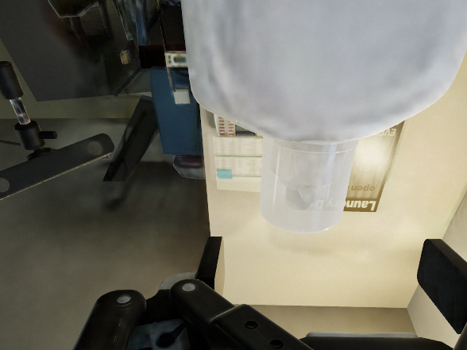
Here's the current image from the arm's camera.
TCP to the clear measuring cup @ column 302, row 195 along tool axis	6.8 cm.
Up or down in image to aim the gripper at the spot at pixel column 234, row 10	Up.
lateral correction for the spot at pixel column 234, row 10	Left.
Up/down to aim the gripper at the spot at pixel column 270, row 112 (camera frame)	Up.
end effector lateral offset to the spot at pixel column 406, row 89	Right 5.5 cm.
the spot at pixel column 270, row 112 lateral position vs fingertips	Left 2.1 cm.
wrist-cam vertical offset from the tool axis to the spot at pixel column 406, row 89	Up 6.6 cm.
